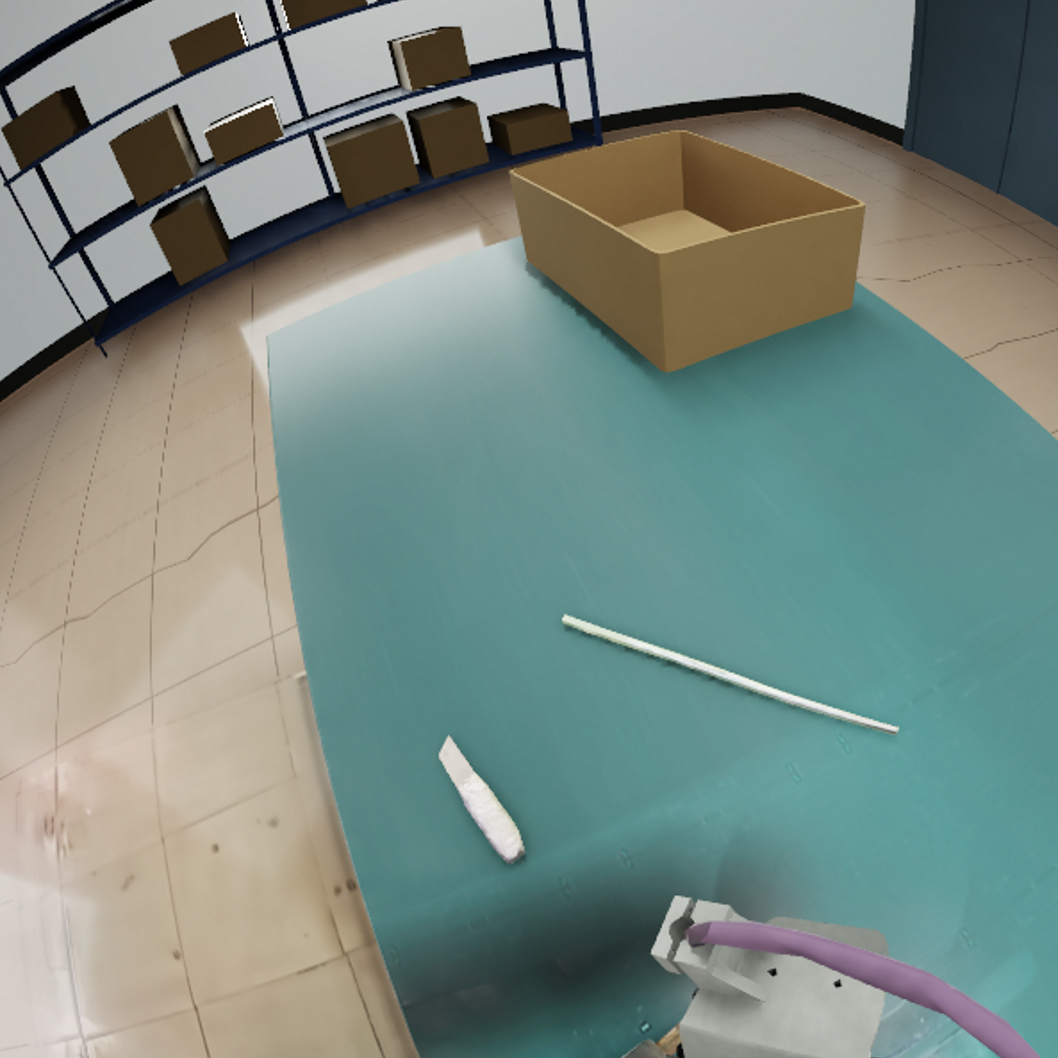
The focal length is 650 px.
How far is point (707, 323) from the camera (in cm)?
66.5
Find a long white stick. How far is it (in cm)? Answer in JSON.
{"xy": [571, 619], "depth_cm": 51.8}
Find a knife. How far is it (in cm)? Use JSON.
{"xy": [470, 784], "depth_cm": 45.1}
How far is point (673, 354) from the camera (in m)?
0.676
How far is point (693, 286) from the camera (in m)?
0.617
